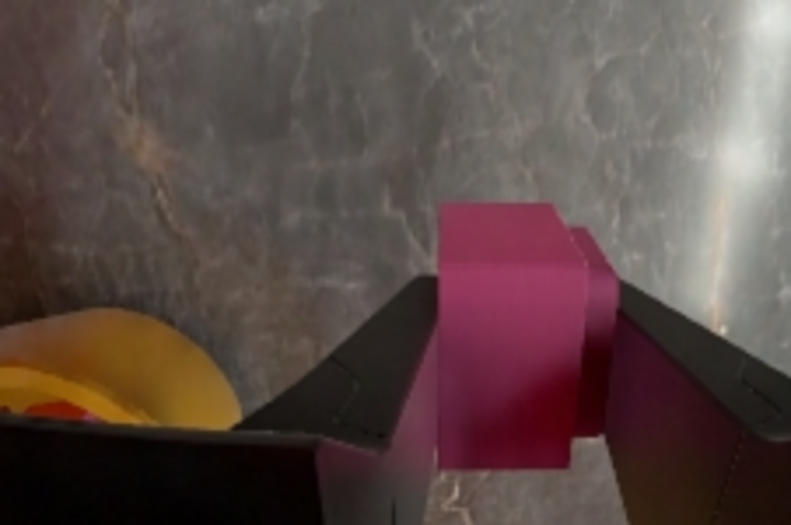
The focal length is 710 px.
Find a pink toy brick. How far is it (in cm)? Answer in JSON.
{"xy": [516, 274], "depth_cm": 8.9}
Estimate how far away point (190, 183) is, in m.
0.196
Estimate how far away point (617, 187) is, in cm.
19.3
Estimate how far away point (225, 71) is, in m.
0.184
